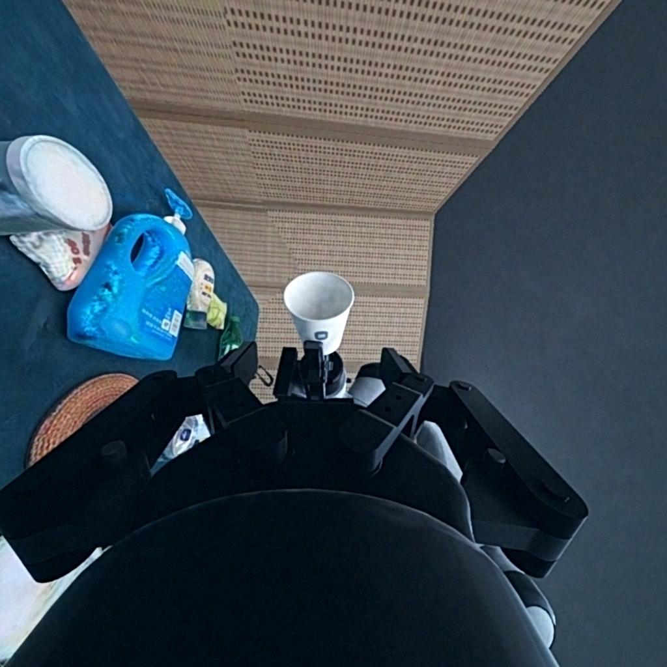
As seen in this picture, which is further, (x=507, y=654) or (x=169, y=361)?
(x=169, y=361)

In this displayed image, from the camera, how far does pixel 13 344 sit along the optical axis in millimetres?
217

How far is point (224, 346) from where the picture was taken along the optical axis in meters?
0.637

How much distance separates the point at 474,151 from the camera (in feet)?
2.973

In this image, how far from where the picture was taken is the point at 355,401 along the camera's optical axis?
16.61 inches

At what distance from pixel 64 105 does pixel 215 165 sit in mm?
1007

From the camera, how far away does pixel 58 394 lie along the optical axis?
0.845ft

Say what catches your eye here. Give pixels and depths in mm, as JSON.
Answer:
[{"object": "blue detergent bottle", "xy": [116, 292], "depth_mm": 262}, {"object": "white paper cup", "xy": [314, 307], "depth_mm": 276}]

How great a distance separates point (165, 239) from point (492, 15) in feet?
3.161

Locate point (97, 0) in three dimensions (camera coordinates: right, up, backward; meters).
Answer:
(-0.608, 0.858, -0.549)

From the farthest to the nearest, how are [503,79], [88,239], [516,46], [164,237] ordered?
[503,79], [516,46], [164,237], [88,239]

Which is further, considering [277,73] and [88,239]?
[277,73]

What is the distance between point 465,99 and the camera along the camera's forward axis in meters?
0.725

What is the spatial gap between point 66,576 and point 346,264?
4.465 feet

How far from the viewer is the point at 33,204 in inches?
6.53

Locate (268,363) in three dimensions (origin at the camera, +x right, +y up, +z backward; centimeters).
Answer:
(-42.5, -19.6, -138.4)

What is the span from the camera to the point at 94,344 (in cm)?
27.6

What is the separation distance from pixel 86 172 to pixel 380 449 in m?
0.330
